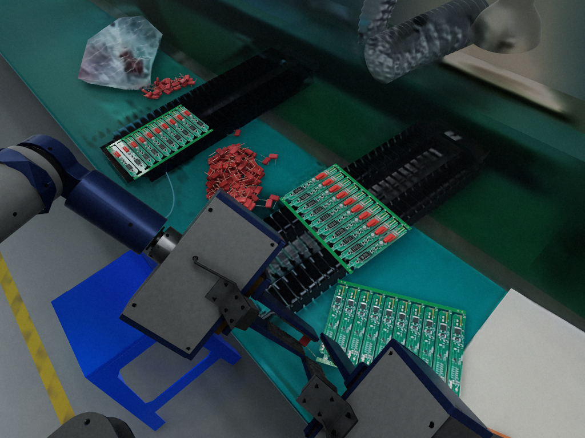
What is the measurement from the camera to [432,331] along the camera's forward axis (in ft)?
1.505

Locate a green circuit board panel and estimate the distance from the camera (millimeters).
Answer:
(456, 359), 437 millimeters

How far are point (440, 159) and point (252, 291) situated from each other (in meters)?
0.424

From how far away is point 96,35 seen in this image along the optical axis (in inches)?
37.62

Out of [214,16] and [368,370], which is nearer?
[368,370]

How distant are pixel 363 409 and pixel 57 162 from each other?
1.066ft

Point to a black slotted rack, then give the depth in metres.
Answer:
[432,173], 0.579 metres

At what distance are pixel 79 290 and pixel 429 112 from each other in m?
0.901

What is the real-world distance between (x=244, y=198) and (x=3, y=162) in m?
0.349

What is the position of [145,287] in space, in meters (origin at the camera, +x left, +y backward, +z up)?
(0.139, -0.343, -0.064)

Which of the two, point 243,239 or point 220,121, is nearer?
point 243,239

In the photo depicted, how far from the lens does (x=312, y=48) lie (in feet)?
2.885

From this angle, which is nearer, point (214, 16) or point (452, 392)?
point (452, 392)

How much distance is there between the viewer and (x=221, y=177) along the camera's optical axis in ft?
2.112

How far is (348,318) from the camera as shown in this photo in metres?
0.479

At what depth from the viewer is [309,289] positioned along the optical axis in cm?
48.3

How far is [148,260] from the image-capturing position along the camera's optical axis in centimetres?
98.5

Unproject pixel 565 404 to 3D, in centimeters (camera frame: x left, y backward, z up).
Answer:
(-30.6, -40.7, -20.8)

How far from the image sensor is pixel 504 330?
459mm
